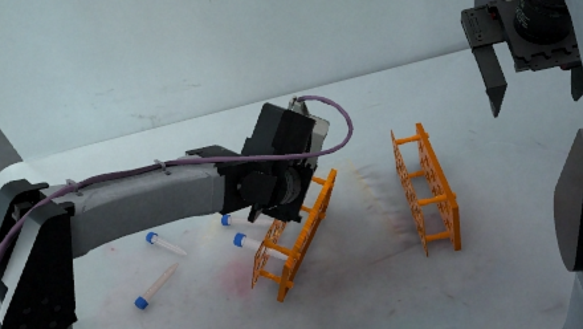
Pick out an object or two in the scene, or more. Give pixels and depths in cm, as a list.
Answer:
- orange rack [313,224]: 91.9 cm

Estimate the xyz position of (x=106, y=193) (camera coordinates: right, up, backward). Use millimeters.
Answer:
(-173, -27, -494)

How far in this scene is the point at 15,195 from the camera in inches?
18.34

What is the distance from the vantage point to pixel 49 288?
449 mm

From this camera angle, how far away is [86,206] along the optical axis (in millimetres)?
471

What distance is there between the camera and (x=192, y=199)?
1.841 feet

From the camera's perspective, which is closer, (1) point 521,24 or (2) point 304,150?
(1) point 521,24

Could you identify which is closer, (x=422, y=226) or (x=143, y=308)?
(x=422, y=226)

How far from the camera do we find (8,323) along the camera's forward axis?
0.431 m

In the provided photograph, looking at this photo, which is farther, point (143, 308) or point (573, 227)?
point (143, 308)

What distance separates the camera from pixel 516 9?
561mm

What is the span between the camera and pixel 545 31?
535 mm

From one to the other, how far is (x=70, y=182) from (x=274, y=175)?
0.252 meters

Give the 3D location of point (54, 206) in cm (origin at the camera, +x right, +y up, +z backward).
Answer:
(-20.1, -3.5, -44.8)

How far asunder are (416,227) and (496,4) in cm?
43.0

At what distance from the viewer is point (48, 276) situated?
44.5 cm

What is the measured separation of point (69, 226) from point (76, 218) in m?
0.017

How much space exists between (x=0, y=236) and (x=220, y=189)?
216mm
